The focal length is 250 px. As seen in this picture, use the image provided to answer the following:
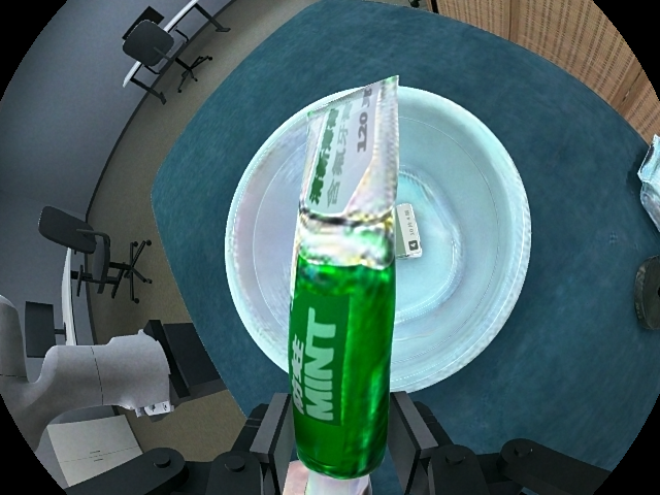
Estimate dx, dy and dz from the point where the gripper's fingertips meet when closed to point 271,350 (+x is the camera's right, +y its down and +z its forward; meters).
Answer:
(-0.051, 0.018, 0.109)

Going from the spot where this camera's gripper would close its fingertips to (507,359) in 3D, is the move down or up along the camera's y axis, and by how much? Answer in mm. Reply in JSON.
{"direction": "down", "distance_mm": 45}

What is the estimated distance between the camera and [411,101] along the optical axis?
6.93 inches

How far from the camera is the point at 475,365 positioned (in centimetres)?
19.7

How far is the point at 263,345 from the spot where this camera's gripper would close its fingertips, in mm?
128

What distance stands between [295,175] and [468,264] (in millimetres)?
201

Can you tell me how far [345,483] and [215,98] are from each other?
26.53 inches

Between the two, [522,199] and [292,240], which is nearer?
[522,199]

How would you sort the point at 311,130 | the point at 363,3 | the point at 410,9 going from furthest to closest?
the point at 363,3, the point at 410,9, the point at 311,130

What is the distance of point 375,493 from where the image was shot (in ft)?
0.653

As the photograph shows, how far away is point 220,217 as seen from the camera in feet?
1.232

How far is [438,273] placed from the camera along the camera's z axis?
0.744 feet

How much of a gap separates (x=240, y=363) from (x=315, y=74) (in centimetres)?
47.2

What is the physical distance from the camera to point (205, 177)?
1.367 feet

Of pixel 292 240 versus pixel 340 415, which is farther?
pixel 292 240

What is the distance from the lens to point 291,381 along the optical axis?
0.080 metres

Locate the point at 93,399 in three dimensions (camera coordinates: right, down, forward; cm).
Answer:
(-37.7, 24.2, 21.1)

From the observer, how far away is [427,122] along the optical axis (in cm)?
18.8

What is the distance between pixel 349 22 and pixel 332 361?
1.858 feet

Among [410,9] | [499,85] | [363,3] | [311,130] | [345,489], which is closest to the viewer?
[345,489]

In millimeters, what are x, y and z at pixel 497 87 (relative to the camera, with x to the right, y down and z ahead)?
(220, -210, 225)

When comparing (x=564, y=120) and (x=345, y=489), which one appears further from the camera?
(x=564, y=120)

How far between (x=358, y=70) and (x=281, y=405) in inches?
16.35

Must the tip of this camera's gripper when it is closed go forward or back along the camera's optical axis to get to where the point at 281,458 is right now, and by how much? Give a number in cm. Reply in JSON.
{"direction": "back", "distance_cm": 2.4}

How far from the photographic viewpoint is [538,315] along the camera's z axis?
17.8cm

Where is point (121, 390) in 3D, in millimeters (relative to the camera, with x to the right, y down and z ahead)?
(-349, 239, 261)
